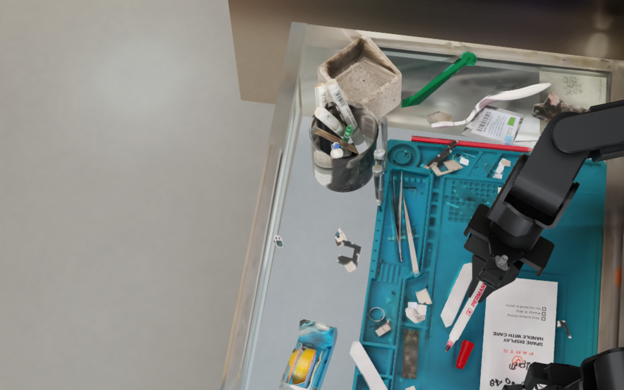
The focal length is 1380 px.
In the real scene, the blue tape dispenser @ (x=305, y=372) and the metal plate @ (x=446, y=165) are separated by 0.38 m, point to point.
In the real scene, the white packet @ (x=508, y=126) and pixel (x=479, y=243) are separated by 0.36 m, point to point.
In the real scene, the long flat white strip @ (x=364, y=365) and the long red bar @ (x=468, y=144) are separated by 0.36 m, point to point.
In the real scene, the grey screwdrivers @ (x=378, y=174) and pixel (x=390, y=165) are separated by 0.13 m, point to point.
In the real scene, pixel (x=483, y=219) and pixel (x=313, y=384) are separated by 0.29 m, point to point.
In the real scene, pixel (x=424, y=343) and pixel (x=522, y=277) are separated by 0.16 m, point to point.
